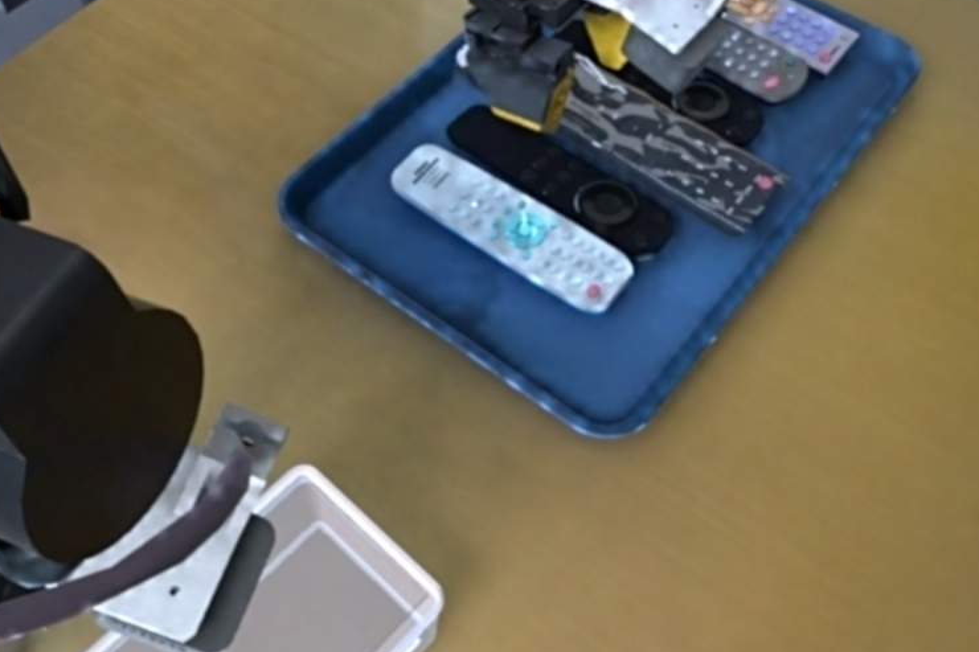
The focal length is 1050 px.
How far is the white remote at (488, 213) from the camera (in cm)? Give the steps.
Actual size ≈ 15.4 cm
Edges: (403, 162), (620, 292)
Size in the image = √((620 − 403)² + (292 − 162)²) = 253 px
Depth = focal length × actual size ÷ size in the image = 1050 × 15.4 ÷ 253 = 63.9 cm
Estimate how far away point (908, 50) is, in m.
0.697
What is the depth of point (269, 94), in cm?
69.2
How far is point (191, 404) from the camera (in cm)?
24.6
